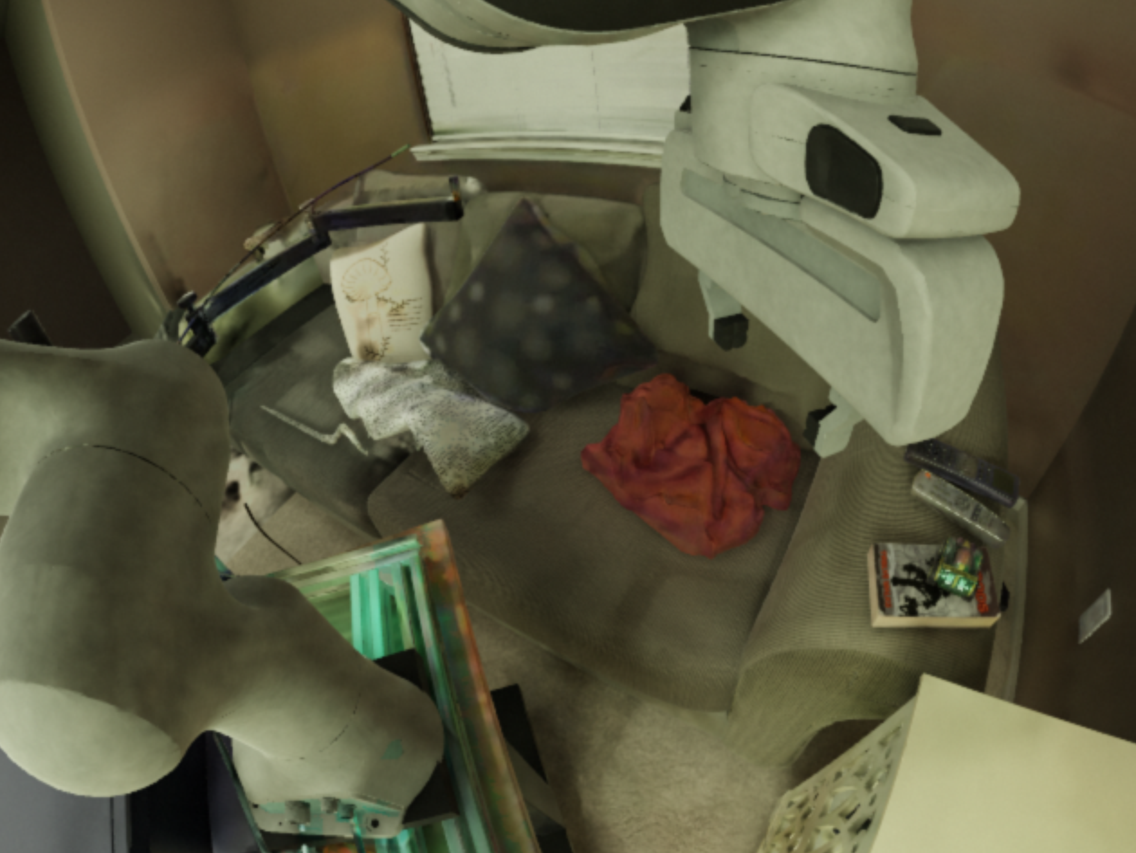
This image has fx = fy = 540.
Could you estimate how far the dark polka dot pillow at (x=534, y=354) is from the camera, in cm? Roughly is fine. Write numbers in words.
One hundred twenty-three centimetres

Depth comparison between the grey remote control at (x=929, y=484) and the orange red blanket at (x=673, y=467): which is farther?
The orange red blanket

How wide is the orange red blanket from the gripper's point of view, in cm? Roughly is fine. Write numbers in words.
Thirty-five centimetres

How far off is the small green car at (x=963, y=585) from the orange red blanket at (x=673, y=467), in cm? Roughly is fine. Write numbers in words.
Fifty-seven centimetres

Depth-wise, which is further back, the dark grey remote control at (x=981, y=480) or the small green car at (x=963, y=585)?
The dark grey remote control

